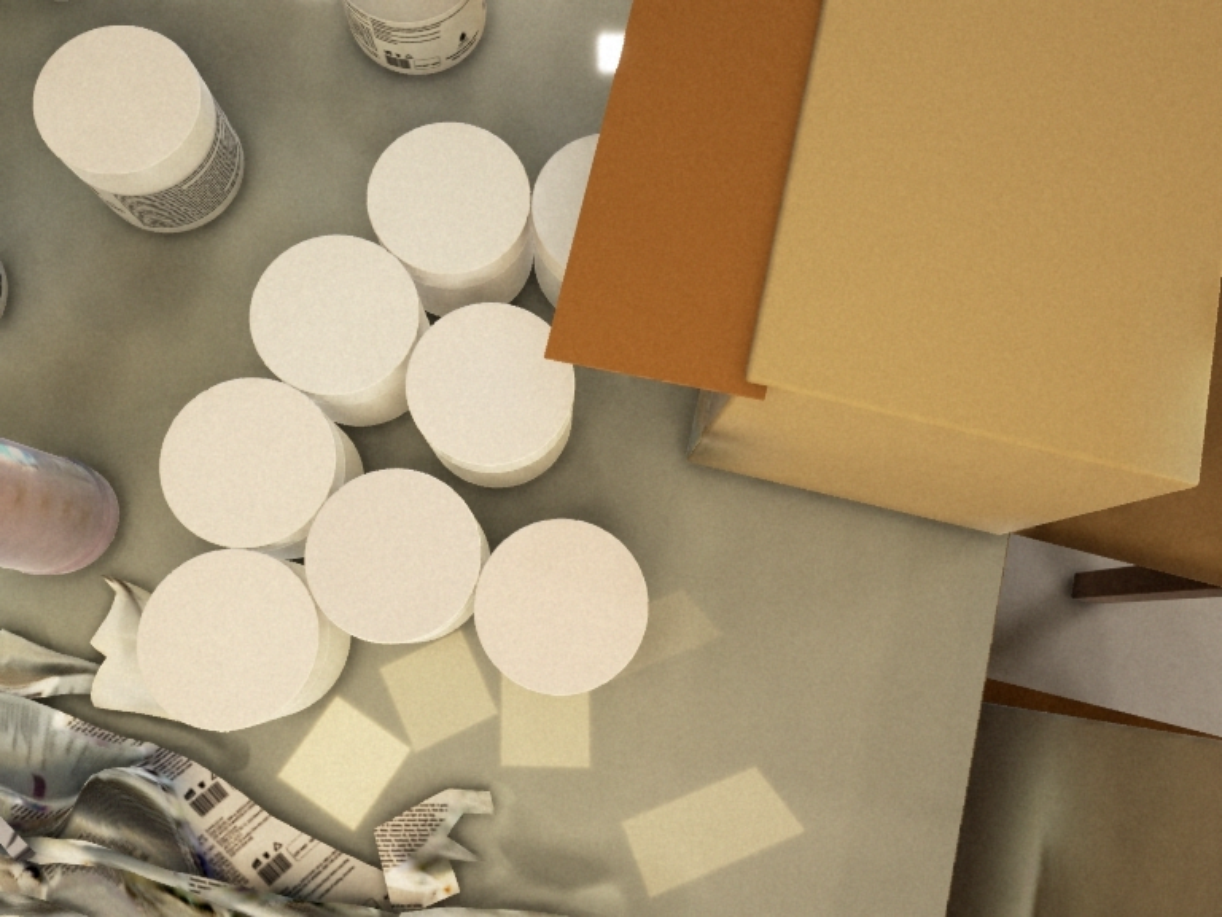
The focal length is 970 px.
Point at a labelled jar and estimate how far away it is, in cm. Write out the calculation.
Location: (443, 43)
Edges: (355, 37), (480, 37)
Size in the image = 480 - 355 = 125 px
Actual size ≈ 8.9 cm
Distance = focal length · actual size / size in the image = 970 · 8.9 / 125 = 69.1 cm
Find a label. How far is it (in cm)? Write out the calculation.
Location: (411, 842)
Edges: (420, 803), (458, 893)
Size in the image = √((458 - 420)² + (893 - 803)²) = 98 px
Actual size ≈ 6.0 cm
Distance = focal length · actual size / size in the image = 970 · 6.0 / 98 = 59.4 cm
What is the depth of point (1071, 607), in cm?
143.4
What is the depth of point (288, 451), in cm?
56.6
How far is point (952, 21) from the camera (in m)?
0.504
